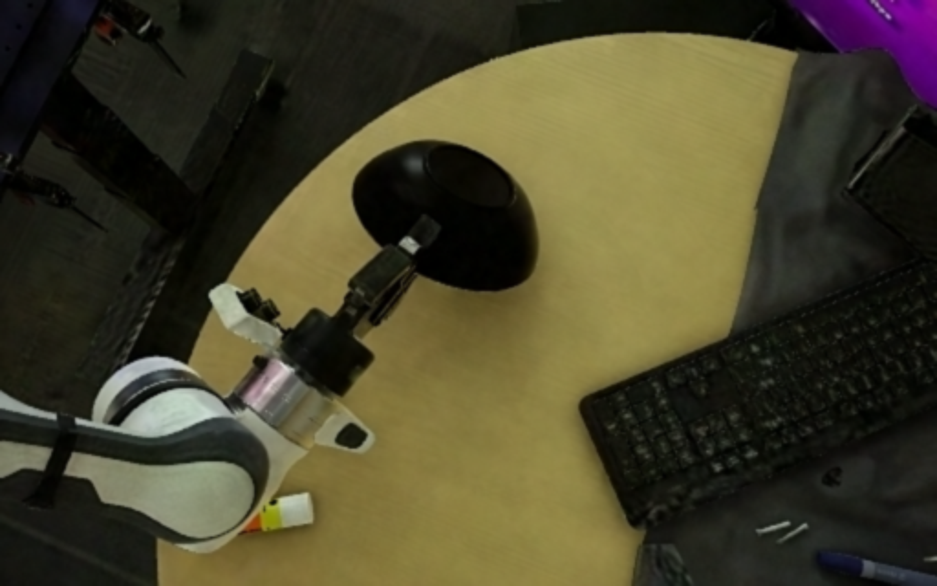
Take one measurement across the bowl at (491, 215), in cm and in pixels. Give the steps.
True size ≈ 19.0 cm
Edge pixels: (373, 158), (532, 272)
Size in pixels = √((532 − 373)² + (272 − 158)²) = 196 px
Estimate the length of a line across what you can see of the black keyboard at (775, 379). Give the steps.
True size ≈ 14.4 cm
Edge pixels: (753, 326), (810, 459)
Size in pixels = √((810 − 753)² + (459 − 326)²) = 145 px
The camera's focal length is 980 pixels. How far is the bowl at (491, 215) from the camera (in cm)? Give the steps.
Depth = focal length × true size / size in pixels = 980 × 19.0 / 196 = 95.0 cm
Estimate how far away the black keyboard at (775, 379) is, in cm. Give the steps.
Depth = focal length × true size / size in pixels = 980 × 14.4 / 145 = 97.3 cm
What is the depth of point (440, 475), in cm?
99.7
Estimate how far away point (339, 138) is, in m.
1.821
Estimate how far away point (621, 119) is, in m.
1.072
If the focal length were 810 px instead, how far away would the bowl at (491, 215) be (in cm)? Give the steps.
Depth = focal length × true size / size in pixels = 810 × 19.0 / 196 = 78.5 cm
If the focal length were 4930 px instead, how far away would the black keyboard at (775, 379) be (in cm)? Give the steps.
Depth = focal length × true size / size in pixels = 4930 × 14.4 / 145 = 489.6 cm
